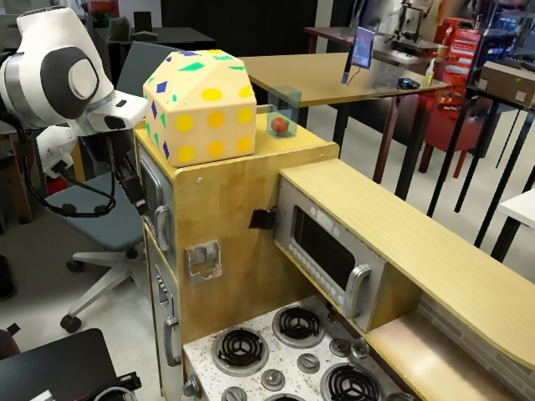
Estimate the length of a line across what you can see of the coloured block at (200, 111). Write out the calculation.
True size: about 23.1 cm
Endpoints: (196, 51), (204, 162)
Size in the image = sqrt((204 - 196)^2 + (162 - 51)^2) = 111 px
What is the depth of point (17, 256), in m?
2.034
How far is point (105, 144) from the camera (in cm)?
65.6
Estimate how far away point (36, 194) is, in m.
0.586
